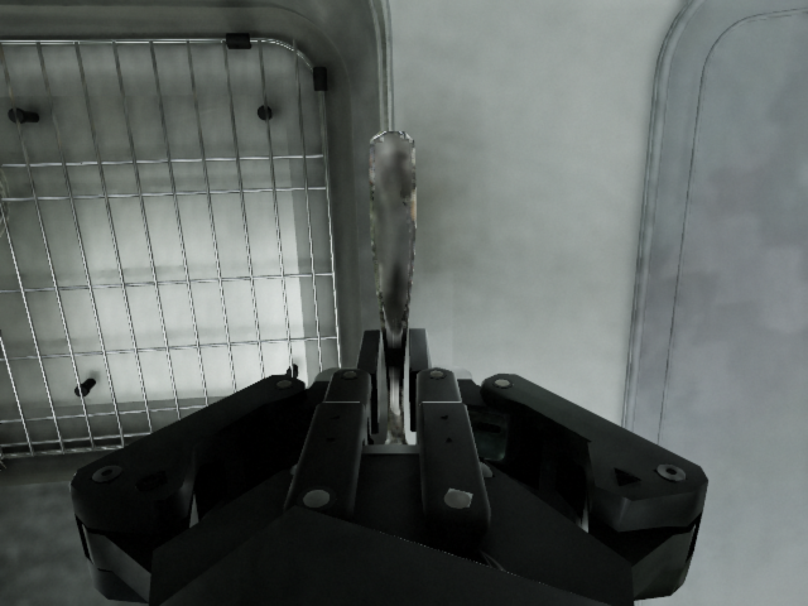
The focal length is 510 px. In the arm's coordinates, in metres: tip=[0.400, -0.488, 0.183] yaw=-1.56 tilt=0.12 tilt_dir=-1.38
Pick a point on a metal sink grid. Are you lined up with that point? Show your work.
Metal sink grid: at (321, 78)
Where the gripper would land: (375, 273)
Gap right in the image ≈ -0.032 m
Gap up in the image ≈ 0.126 m
Image right, in the arm's axes = (cos(yaw), sin(yaw)) = (cos(-1.56), sin(-1.56)) = (0.011, -1.000)
Image up, in the arm's axes = (-sin(yaw), cos(yaw)) = (1.000, 0.011)
Move = gap right · image right + gap up · image up = -0.032 · (0.011, -1.000) + 0.126 · (1.000, 0.011) = (0.126, 0.033) m
Goal = tip + move = (0.400, -0.488) + (0.126, 0.033) = (0.526, -0.455) m
Distance to move = √(0.126² + 0.033²) = 0.130 m
Lined up (within 0.02 m)? 0.130 ≥ 0.02, so no
